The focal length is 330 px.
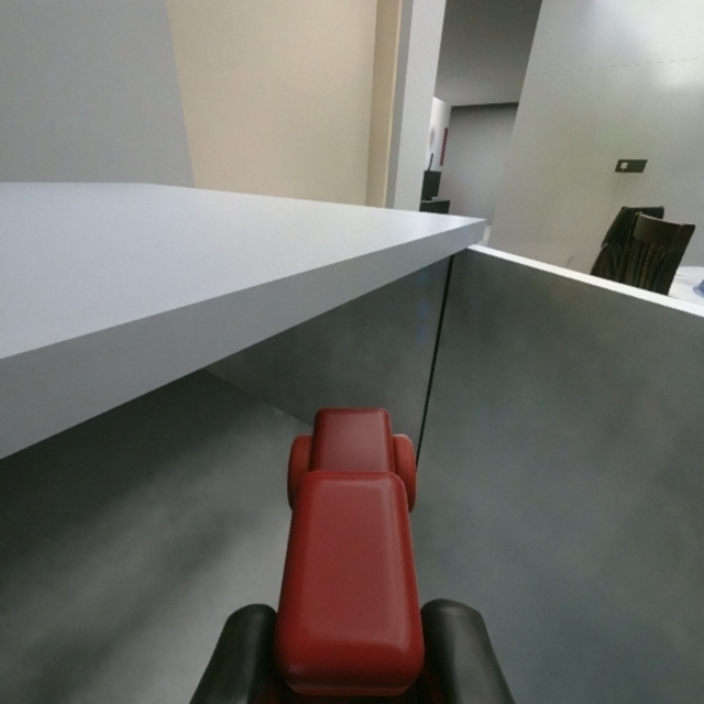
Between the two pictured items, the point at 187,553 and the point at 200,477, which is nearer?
the point at 187,553

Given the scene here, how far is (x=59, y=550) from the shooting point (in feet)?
1.136

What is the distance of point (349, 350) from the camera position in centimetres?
42.4

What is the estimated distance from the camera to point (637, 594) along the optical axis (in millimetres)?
186

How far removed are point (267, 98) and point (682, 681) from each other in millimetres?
1168

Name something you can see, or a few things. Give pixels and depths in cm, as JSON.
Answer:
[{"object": "dark wooden chair", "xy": [656, 255], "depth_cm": 117.4}]

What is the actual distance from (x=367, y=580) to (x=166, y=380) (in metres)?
0.070

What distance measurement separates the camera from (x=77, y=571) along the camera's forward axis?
33.0cm

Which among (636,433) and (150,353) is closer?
(150,353)

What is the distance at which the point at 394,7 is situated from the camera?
41.01 inches

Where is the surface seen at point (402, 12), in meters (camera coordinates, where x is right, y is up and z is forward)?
(0.157, 1.063, 1.049)

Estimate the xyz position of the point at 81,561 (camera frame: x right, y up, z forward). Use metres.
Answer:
(-0.272, -0.211, 0.338)

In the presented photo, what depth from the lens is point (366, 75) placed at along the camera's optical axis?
1.133 metres

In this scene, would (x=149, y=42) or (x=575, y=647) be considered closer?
(x=575, y=647)

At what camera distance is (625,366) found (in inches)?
6.88

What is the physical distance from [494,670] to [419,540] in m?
0.393

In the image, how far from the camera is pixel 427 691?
0.091m

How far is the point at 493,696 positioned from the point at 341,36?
1.393m
